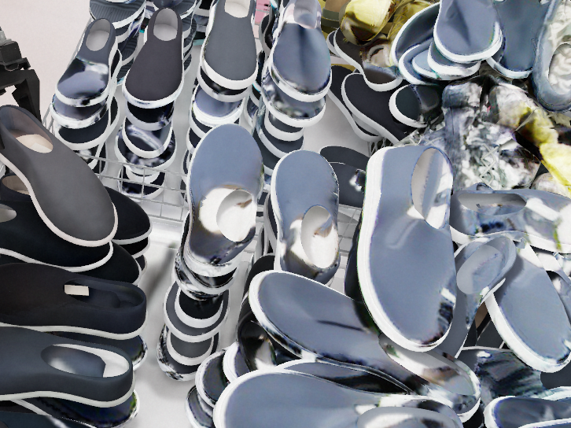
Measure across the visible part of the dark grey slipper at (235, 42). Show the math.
Real size ≈ 8.8 cm
Opposite edges: (203, 42), (255, 42)
Apparent size = 255 - 203 = 52 px
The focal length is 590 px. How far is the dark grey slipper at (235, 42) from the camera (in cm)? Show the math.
Distance from the camera = focal length · real size / apparent size = 590 · 8.8 / 52 = 99.8 cm
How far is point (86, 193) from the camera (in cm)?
77.6
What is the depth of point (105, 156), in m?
1.228
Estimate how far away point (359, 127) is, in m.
1.345
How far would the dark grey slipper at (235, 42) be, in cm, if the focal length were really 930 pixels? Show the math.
Distance from the camera = focal length · real size / apparent size = 930 · 8.8 / 52 = 157.4 cm
